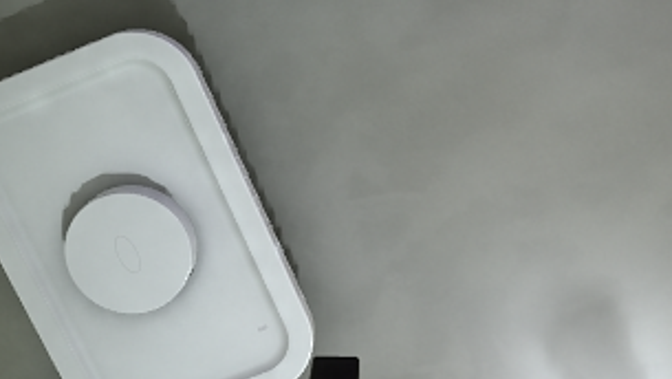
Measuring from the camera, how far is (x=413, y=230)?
46.4cm

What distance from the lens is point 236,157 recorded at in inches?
16.91

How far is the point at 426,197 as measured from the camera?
0.460 m

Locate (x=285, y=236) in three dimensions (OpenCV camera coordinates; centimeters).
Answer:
(-2.2, 2.1, 46.8)

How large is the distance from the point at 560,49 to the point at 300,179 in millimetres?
123

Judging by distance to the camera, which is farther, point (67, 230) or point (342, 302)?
point (342, 302)

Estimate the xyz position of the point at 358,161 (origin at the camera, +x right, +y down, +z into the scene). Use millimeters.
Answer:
(10, -12, 458)

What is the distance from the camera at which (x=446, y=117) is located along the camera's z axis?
0.451m

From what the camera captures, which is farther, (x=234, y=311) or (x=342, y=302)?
(x=342, y=302)

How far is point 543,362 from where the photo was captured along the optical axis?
0.475 meters

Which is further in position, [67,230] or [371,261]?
[371,261]

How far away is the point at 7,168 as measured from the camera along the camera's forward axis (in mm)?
434

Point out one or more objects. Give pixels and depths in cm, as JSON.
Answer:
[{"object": "white lid", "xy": [208, 309], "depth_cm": 44.4}]

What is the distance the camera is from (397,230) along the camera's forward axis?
464mm

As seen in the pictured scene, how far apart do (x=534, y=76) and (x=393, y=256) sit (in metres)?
0.099

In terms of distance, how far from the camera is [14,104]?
1.397 feet

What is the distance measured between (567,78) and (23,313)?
258 mm

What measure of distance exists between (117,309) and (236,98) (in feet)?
0.326
